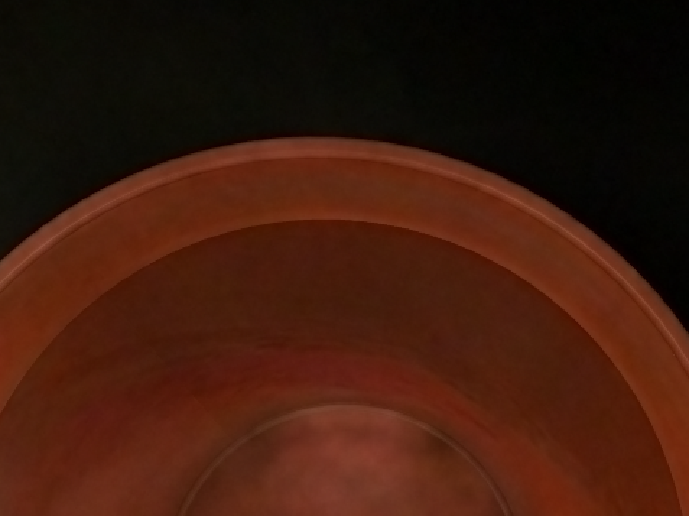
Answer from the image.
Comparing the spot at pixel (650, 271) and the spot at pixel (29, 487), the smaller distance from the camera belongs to the spot at pixel (29, 487).
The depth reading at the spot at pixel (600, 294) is 118mm.
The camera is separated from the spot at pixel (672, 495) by 125mm.
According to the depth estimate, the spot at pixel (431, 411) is 184mm from the camera.
